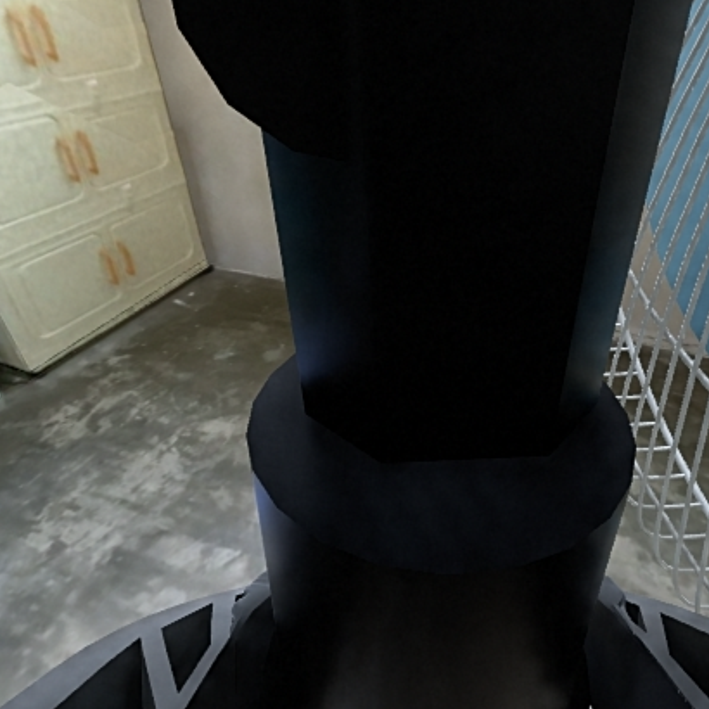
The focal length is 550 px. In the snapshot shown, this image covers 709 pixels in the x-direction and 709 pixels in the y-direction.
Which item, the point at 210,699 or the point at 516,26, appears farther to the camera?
the point at 210,699

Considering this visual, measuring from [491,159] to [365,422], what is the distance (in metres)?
0.027

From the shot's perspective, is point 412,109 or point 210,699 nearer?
point 412,109

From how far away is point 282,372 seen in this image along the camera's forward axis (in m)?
0.068

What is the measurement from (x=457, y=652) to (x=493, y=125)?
4.5cm

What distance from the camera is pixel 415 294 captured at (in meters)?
0.043

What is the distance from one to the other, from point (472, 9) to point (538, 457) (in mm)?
40

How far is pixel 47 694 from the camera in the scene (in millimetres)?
66

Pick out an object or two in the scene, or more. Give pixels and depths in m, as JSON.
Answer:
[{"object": "fan stand", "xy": [407, 118], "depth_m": 0.035}]

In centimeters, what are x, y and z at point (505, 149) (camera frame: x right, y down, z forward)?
(1.1, -1.4, 3.6)

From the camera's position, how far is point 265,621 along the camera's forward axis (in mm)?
87

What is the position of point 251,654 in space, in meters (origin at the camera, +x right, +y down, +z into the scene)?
(-0.014, 0.043, 0.082)

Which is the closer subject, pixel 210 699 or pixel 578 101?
pixel 578 101

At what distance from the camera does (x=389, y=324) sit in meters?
0.045

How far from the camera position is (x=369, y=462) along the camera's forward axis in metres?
0.054

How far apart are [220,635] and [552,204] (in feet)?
0.229

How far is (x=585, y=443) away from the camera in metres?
0.055

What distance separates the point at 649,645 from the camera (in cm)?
6.7
